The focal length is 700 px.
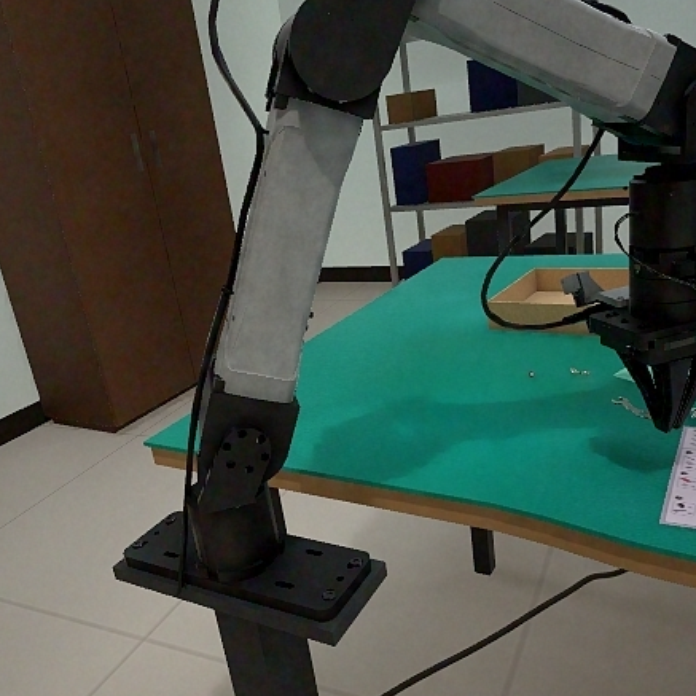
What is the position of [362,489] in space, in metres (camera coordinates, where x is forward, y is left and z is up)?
(0.671, -0.014, -0.136)

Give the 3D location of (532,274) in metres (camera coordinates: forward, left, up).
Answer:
(1.143, -0.297, 0.118)

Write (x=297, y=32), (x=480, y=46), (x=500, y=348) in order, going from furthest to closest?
(x=500, y=348)
(x=480, y=46)
(x=297, y=32)

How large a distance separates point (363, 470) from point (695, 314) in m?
0.317

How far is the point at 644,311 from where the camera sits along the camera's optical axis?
1.792ft

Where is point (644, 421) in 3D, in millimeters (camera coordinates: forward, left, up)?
(696, -290, -72)

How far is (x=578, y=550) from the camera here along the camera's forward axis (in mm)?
562

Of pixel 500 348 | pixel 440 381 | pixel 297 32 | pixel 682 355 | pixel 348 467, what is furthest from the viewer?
pixel 500 348

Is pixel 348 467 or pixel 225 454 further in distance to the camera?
pixel 348 467

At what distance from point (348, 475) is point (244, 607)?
0.199 m

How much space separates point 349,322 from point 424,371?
0.924 feet

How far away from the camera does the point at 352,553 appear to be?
20.62 inches

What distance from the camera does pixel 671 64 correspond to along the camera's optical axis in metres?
0.470

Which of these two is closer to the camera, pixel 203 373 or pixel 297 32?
pixel 297 32

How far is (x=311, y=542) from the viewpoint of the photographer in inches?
21.44

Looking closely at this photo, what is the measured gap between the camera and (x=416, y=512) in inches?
25.46

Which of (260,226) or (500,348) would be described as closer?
(260,226)

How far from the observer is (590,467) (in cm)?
62.7

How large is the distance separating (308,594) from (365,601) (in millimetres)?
44

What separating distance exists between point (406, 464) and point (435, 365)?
26.2 centimetres

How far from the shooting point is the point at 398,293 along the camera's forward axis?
1285 millimetres

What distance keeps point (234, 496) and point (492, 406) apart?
377 millimetres

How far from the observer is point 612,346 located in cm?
55.4
